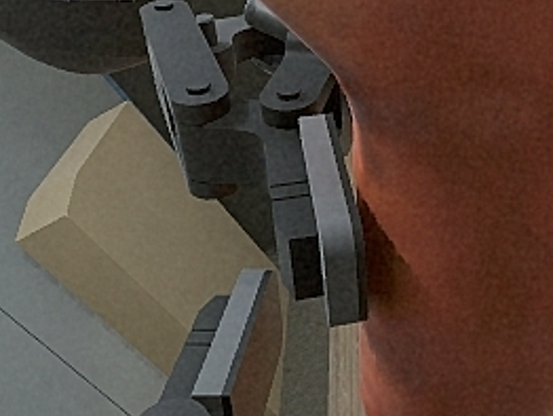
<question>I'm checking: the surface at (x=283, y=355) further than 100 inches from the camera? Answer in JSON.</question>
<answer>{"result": false}</answer>
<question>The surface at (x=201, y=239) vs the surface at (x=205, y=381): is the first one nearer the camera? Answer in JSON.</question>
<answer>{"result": false}</answer>
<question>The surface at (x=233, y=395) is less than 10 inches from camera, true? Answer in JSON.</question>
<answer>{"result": true}</answer>
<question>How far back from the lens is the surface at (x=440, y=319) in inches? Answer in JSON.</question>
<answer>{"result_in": 4.7}</answer>
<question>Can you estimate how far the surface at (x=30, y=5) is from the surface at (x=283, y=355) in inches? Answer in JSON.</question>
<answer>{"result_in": 70.5}</answer>
